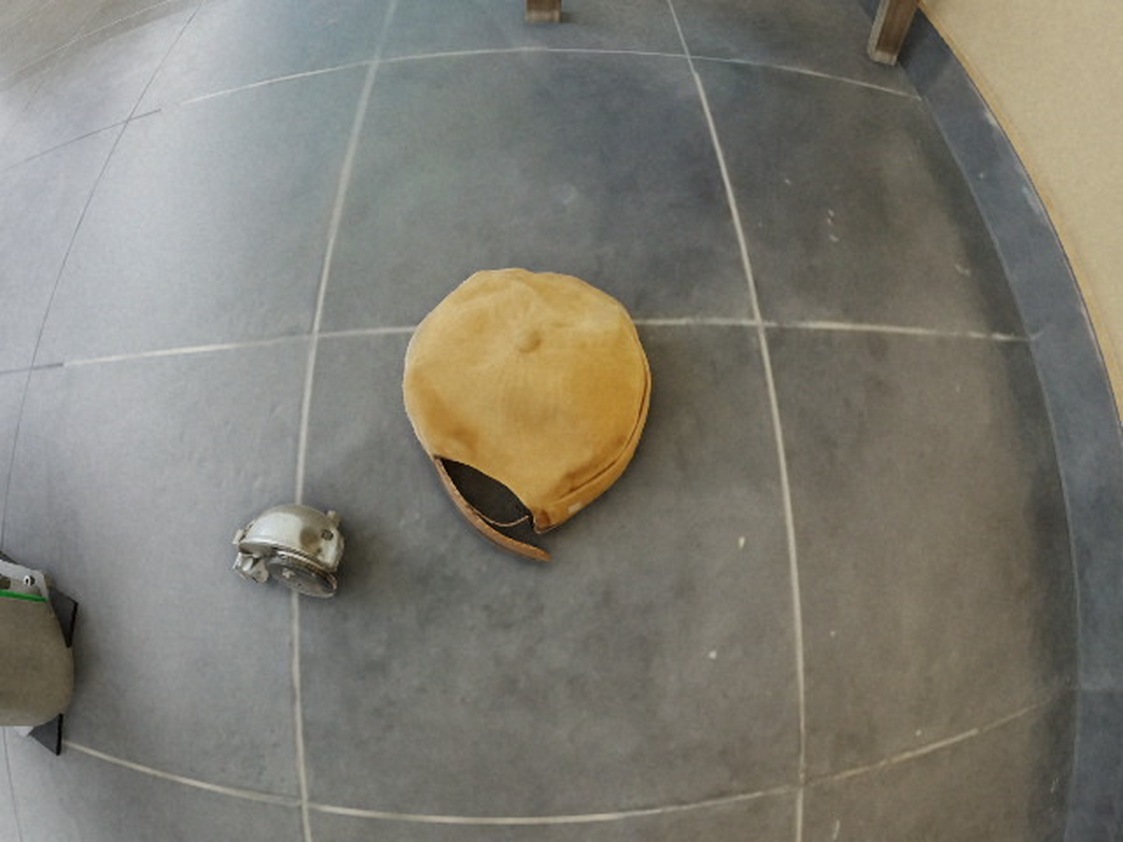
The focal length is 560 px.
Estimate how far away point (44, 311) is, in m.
0.475
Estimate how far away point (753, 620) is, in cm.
40.6
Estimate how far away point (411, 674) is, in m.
0.387
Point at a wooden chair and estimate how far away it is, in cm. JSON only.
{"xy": [897, 16], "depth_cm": 55.4}
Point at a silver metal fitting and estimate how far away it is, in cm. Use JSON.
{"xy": [306, 567], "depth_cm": 35.8}
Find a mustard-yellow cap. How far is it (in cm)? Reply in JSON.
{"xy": [530, 404], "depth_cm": 37.2}
